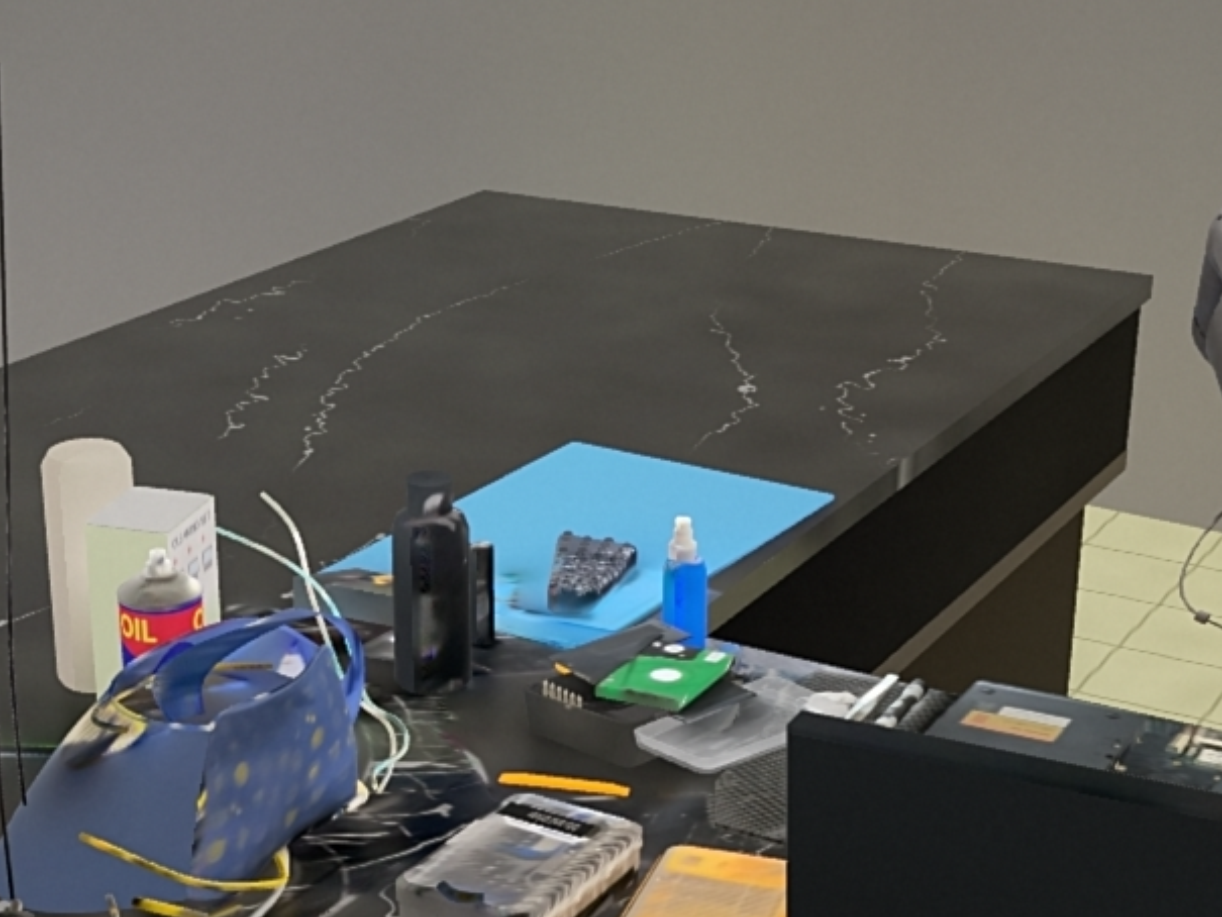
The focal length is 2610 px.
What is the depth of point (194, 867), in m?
1.81
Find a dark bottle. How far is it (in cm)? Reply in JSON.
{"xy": [419, 619], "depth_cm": 212.3}
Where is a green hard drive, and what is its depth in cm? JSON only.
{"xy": [653, 679], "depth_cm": 203.7}
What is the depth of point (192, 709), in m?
1.82
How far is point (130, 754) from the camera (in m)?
1.82
